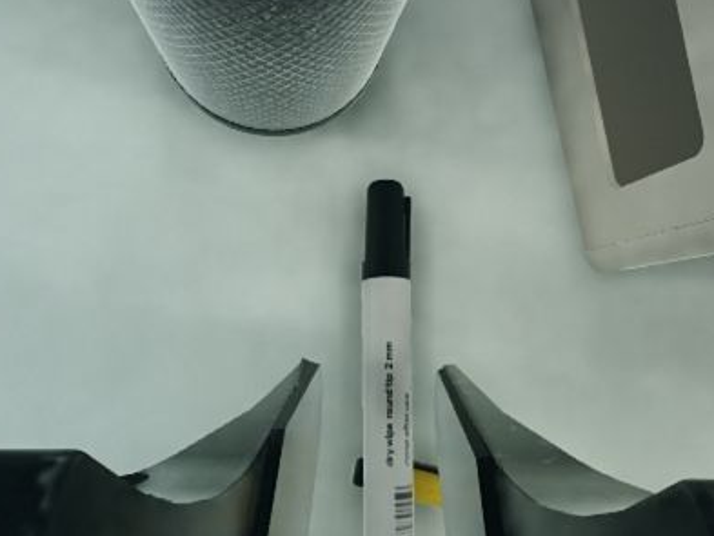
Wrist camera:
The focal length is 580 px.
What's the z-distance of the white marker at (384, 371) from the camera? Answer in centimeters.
About 17.6 cm
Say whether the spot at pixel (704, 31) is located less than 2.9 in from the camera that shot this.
No
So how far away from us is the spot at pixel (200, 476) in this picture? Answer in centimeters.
About 7.5 cm
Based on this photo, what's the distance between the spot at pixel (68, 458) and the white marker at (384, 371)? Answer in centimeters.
About 14.6 cm
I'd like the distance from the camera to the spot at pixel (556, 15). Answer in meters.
About 0.205 m
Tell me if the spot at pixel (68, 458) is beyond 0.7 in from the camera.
Yes
